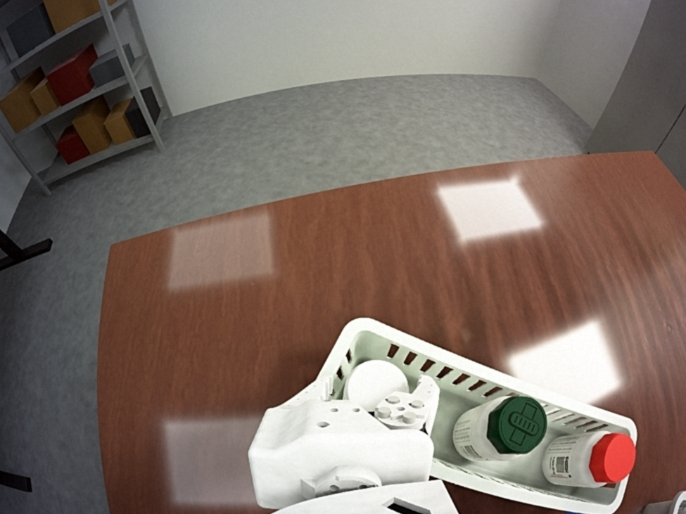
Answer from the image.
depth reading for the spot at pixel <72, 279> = 1185 mm.
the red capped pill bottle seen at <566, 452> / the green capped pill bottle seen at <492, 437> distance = 95 mm.
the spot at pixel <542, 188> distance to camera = 365 mm.
